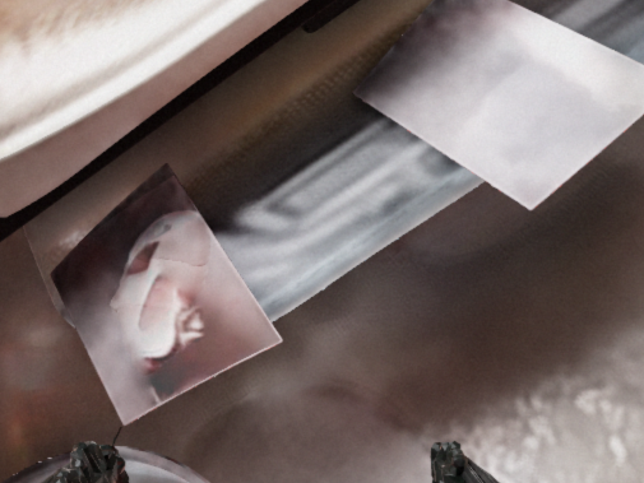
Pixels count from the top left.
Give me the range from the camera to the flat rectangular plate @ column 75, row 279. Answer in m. 0.417 meters
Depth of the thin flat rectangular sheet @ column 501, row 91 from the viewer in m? 0.390 meters
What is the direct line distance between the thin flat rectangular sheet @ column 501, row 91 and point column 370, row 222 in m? 0.102 meters
